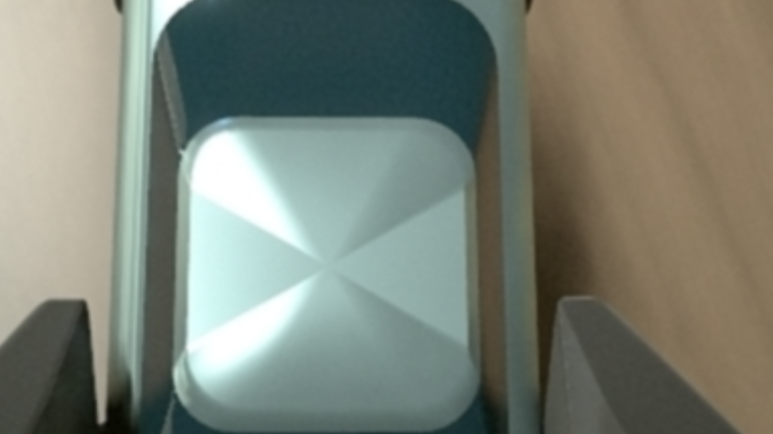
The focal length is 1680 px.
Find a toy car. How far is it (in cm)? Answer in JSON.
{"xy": [360, 279], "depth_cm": 10.9}
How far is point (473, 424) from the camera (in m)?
0.108
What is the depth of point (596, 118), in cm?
17.0
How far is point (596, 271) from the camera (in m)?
0.165
